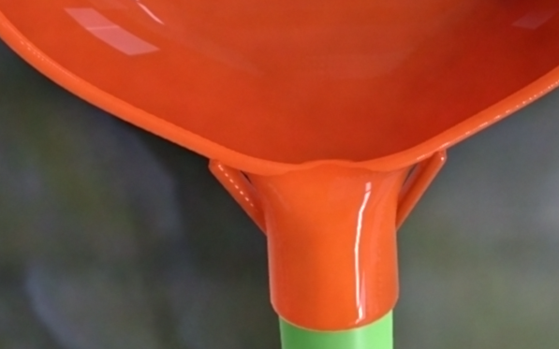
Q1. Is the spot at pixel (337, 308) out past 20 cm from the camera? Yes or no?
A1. no

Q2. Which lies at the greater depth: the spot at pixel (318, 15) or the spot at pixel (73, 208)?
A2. spot at pixel (73, 208)

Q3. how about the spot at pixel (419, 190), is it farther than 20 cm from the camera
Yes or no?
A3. no

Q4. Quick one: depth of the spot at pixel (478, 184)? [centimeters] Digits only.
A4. 12.8

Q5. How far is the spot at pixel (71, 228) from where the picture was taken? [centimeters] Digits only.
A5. 14.4

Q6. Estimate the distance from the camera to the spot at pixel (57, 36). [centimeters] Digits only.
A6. 10.2

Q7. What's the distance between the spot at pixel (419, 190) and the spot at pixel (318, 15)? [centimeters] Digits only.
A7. 3.6

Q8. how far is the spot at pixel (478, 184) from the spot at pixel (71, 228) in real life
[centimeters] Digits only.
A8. 8.6

